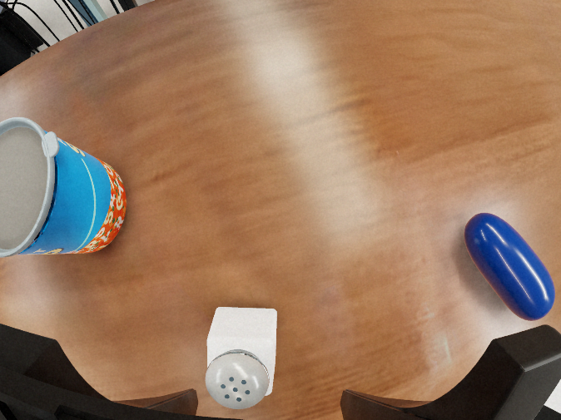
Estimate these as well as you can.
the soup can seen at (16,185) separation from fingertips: 0.162 meters
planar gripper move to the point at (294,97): right: 0.017 meters; up: 0.147 meters
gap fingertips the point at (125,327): 0.108 meters
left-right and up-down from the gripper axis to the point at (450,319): right: 0.129 meters; up: 0.003 meters
